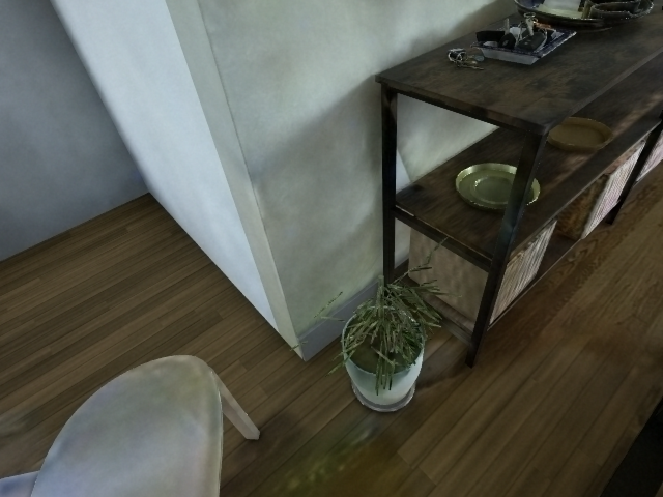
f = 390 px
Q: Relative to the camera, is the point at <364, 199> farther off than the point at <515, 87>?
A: yes
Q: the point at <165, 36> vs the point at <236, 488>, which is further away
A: the point at <236, 488>
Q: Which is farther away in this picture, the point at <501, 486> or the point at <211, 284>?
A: the point at <211, 284>
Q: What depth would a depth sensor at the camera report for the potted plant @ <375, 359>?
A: 91.9 centimeters
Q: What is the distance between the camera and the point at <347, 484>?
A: 93.2 centimeters
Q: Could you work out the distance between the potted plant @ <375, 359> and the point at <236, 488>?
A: 46.9 centimeters
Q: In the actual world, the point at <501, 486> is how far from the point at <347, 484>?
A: 35.9 centimeters
